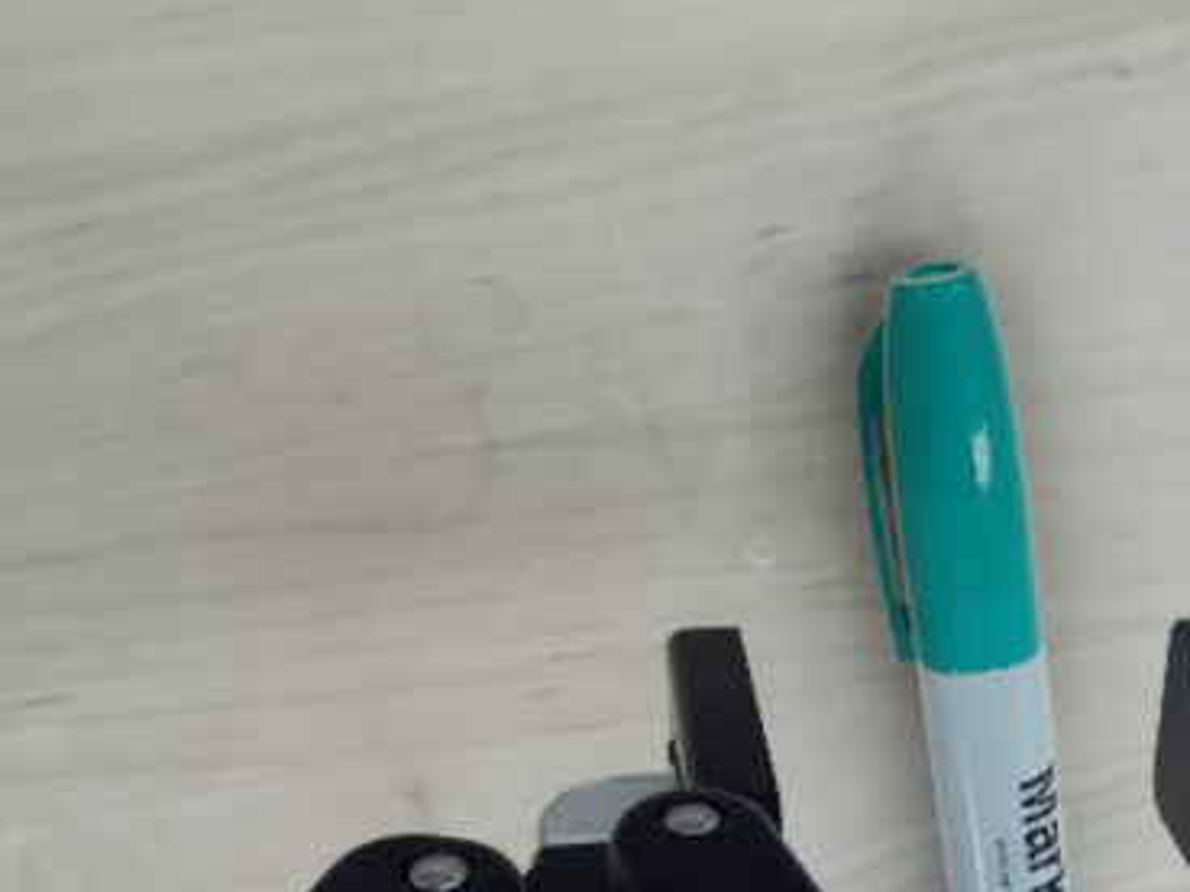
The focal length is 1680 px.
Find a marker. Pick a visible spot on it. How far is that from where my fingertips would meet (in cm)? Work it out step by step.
Where the fingertips would meet: pixel (950, 699), depth: about 17.2 cm
Marker: pixel (1010, 877), depth: about 22.7 cm
Forward = object depth - fingertip depth = 22.7 - 17.2 = 5.5 cm
Right of the fingertips: about 1.6 cm
Down from the fingertips: about 2.5 cm
Total distance = sqrt(forward^2 + right^2 + down^2) = sqrt(5.5^2 + 1.6^2 + 2.5^2) = 6.2 cm
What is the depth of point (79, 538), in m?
0.219
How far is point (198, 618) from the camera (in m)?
0.225
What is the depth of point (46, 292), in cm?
20.8
